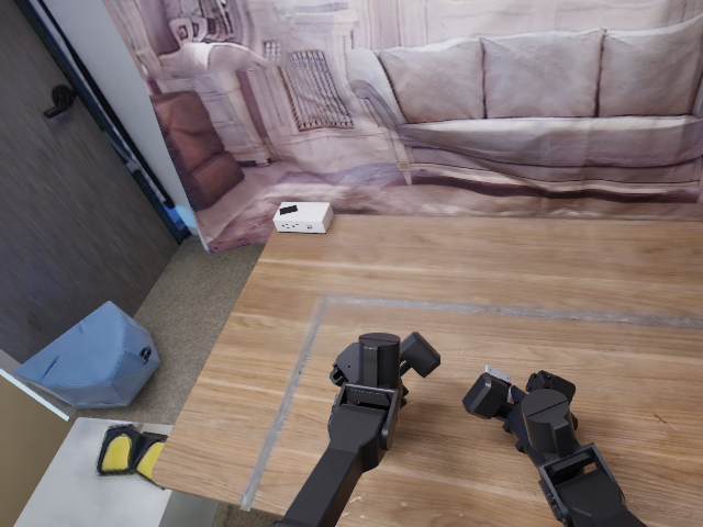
Along the camera's viewing axis, the white box located at (285, 221) is 1.33m out.
From the lens, the blue bin located at (112, 346) is about 1.82m away.
A string stretched from the white box located at (285, 221) to the blue bin located at (112, 346) would measure 0.92m.
